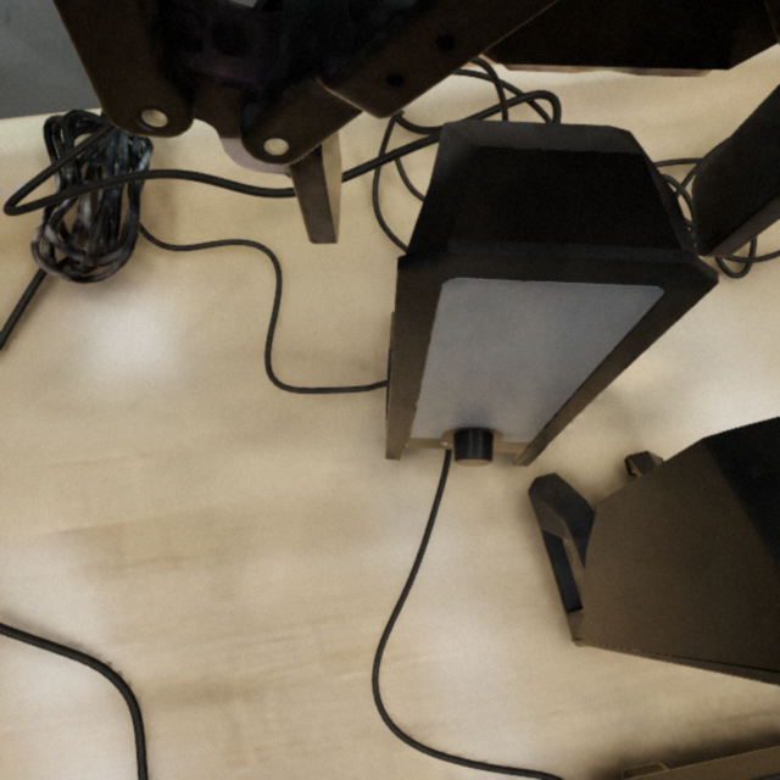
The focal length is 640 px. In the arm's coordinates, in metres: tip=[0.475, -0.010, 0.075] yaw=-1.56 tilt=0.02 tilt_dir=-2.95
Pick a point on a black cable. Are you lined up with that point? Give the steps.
Black cable: pixel (66, 652)
Spot straight below the gripper: (467, 331)
Offset right in the picture ≈ -0.155 m
Offset up in the picture ≈ -0.127 m
Picture right, in the arm's axes = (cos(yaw), sin(yaw)) = (cos(-1.56), sin(-1.56)) = (0.011, -1.000)
Picture up, in the arm's axes = (-sin(yaw), cos(yaw)) = (1.000, 0.011)
Move = offset right · picture right + offset up · picture up = -0.155 · (0.011, -1.000) + (-0.127) · (1.000, 0.011) = (-0.129, 0.154) m
Goal = tip + move = (0.475, -0.010) + (-0.129, 0.154) = (0.346, 0.144) m
Length of the move = √((-0.129)² + 0.154²) = 0.201 m
Lined up (within 0.02 m)? 0.201 ≥ 0.02, so no
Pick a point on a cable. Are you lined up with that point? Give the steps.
Cable: pixel (555, 102)
Spot straight below the gripper: (467, 331)
Offset right in the picture ≈ 0.040 m
Offset up in the picture ≈ 0.111 m
Picture right, in the arm's axes = (cos(yaw), sin(yaw)) = (cos(-1.56), sin(-1.56)) = (0.011, -1.000)
Picture up, in the arm's axes = (-sin(yaw), cos(yaw)) = (1.000, 0.011)
Move = offset right · picture right + offset up · picture up = 0.040 · (0.011, -1.000) + 0.111 · (1.000, 0.011) = (0.111, -0.039) m
Goal = tip + move = (0.475, -0.010) + (0.111, -0.039) = (0.586, -0.049) m
Length of the move = √(0.111² + (-0.039)²) = 0.118 m
Lined up (within 0.02 m)? 0.118 ≥ 0.02, so no
